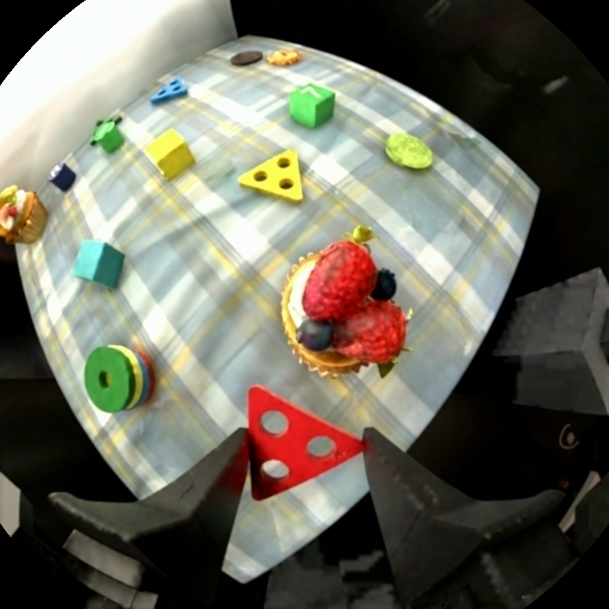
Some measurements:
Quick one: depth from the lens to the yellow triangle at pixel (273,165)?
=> 181 mm
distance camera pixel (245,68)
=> 229 mm
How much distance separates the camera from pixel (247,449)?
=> 90 mm
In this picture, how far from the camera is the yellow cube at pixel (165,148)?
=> 162 mm
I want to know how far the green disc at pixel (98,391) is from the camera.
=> 123 mm
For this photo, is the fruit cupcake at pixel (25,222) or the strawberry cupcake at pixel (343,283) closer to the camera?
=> the strawberry cupcake
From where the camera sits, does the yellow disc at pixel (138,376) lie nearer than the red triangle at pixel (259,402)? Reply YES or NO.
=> NO
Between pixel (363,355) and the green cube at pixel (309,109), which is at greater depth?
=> the green cube at pixel (309,109)
